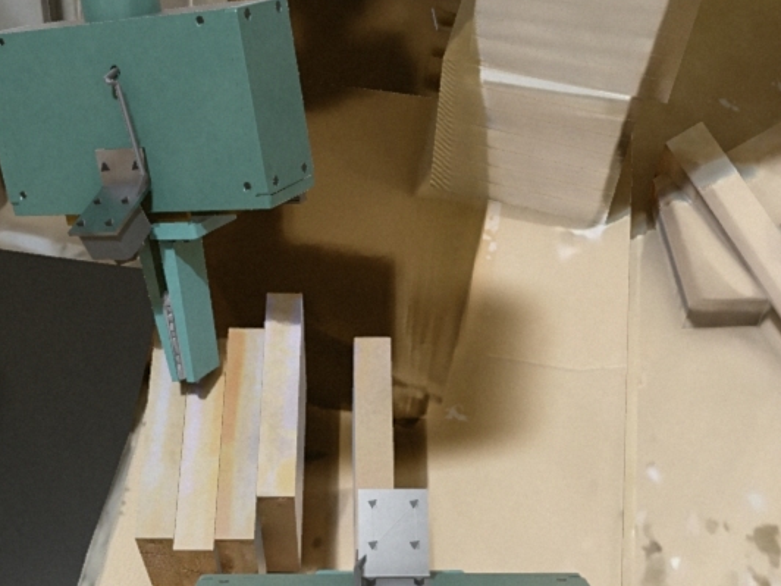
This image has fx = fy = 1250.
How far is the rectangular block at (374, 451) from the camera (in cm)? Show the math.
True size ≈ 2.1 cm
Edge pixels: (352, 451), (393, 451)
Size in pixels = 393 - 352 = 41 px
Distance from the camera = focal length · true size / size in pixels = 1250 · 2.1 / 41 = 64.0 cm
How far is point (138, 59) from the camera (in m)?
0.56
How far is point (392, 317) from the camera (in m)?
0.80
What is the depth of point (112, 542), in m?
0.72
